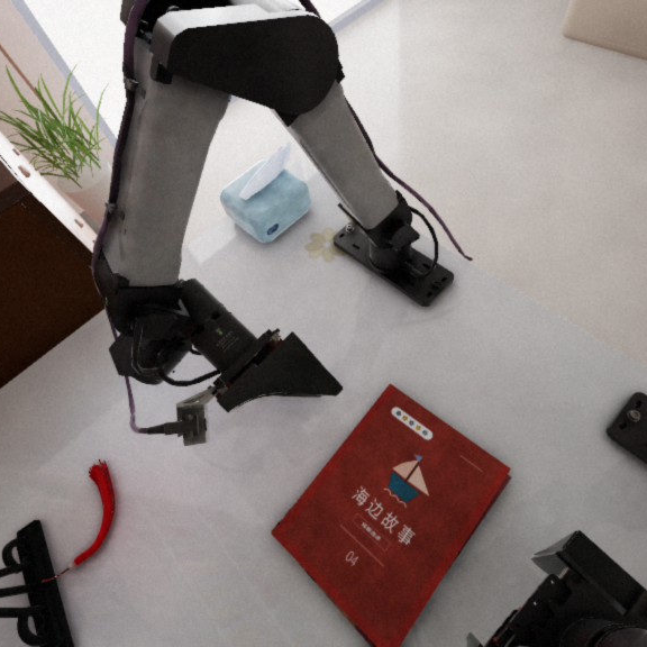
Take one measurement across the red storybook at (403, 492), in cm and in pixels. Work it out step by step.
True span ≈ 22.2 cm
Endpoints: (330, 597), (450, 427)
Apparent span = √((450 - 330)² + (597 - 427)²) = 208 px
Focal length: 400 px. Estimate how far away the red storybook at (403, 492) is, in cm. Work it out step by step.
Depth = focal length × true span / apparent span = 400 × 22.2 / 208 = 42.7 cm
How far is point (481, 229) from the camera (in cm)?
155.6
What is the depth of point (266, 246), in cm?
68.5
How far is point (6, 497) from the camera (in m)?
0.534
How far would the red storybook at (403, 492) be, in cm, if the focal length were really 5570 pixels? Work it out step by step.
Depth = focal length × true span / apparent span = 5570 × 22.2 / 208 = 594.5 cm
